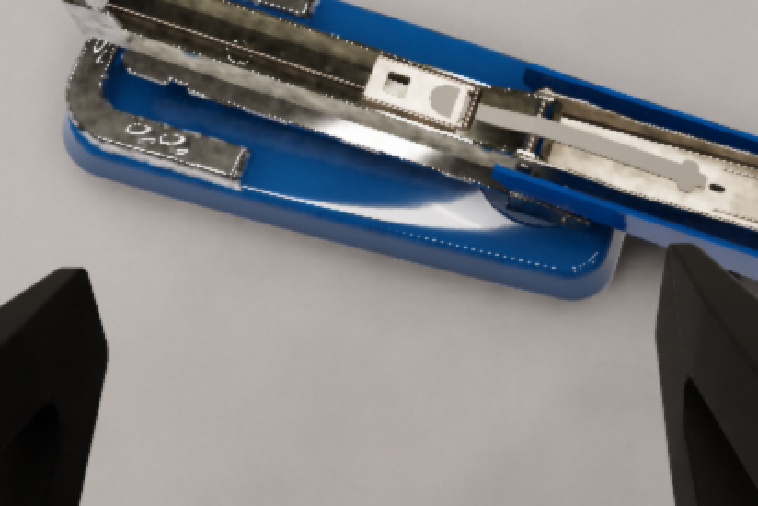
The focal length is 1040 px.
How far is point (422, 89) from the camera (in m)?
0.223
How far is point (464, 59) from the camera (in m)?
0.247
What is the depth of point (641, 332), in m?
0.234
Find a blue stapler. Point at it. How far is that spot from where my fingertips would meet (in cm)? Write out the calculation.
Where the fingertips would meet: pixel (378, 297), depth ≈ 11.8 cm
Blue stapler: pixel (497, 183), depth ≈ 22.7 cm
Ahead = object depth − fingertip depth = 22.7 − 11.8 = 10.9 cm
Right of the fingertips ≈ 1.8 cm
Down from the fingertips ≈ -0.8 cm
Straight-line distance = √(ahead² + right² + down²) = √(10.9² + 1.8² + (-0.8)²) = 11.1 cm
